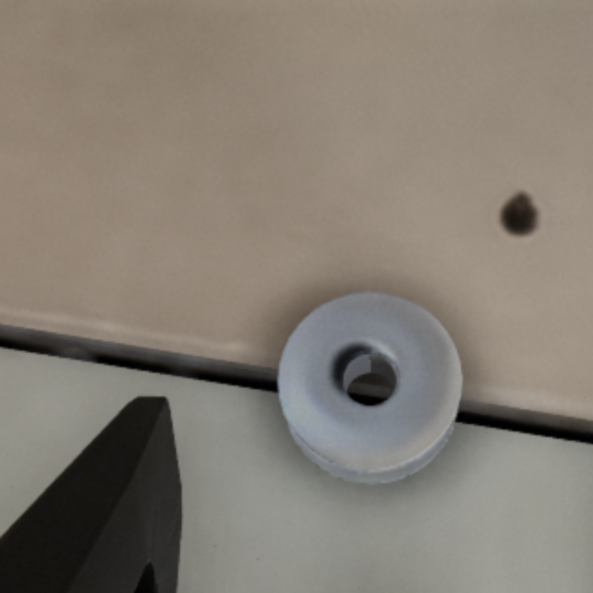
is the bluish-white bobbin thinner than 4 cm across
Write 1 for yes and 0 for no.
1

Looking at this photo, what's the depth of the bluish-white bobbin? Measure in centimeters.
15.6 cm

